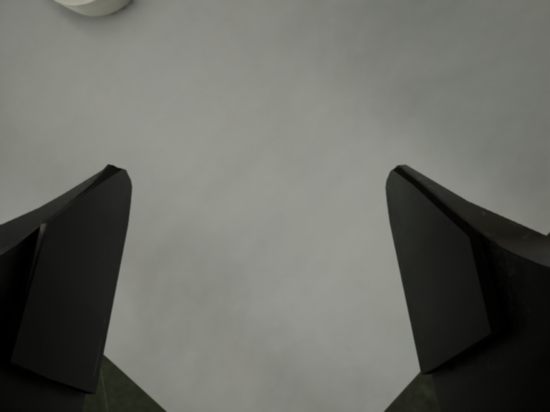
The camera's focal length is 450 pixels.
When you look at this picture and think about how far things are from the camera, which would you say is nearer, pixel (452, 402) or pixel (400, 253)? pixel (452, 402)
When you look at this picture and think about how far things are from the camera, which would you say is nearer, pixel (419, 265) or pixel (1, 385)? pixel (1, 385)
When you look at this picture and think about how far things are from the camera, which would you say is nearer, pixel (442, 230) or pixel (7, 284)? pixel (7, 284)
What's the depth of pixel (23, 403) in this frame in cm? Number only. 9.1
